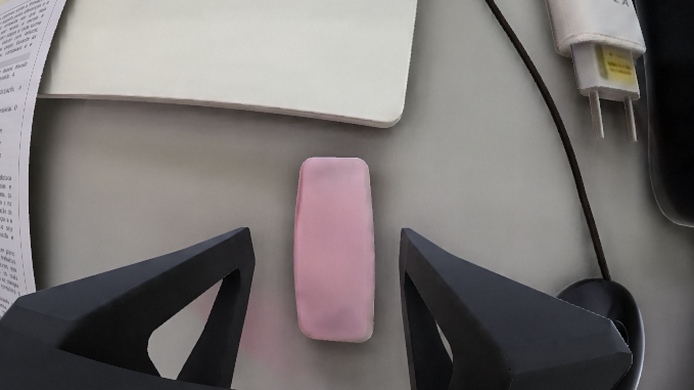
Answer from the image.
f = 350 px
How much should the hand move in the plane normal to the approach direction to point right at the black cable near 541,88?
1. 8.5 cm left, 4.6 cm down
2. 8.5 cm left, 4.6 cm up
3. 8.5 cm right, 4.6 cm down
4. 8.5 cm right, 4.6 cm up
4
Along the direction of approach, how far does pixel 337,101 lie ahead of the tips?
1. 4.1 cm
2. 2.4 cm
2
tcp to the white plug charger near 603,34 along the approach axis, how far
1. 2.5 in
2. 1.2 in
2
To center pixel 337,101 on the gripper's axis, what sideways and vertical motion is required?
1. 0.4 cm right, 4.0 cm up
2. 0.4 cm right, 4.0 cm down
1
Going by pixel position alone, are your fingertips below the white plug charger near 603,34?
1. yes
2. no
1
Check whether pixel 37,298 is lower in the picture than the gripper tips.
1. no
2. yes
2
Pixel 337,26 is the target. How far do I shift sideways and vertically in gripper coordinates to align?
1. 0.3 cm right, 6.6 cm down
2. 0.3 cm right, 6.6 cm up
2
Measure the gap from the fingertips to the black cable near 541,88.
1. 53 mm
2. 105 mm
2
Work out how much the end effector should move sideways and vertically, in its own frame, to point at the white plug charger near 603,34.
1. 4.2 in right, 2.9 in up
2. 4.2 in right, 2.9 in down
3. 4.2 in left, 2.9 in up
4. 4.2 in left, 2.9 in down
1
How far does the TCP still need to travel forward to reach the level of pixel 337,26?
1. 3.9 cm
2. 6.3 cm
1
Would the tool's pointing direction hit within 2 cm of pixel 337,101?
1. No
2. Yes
1
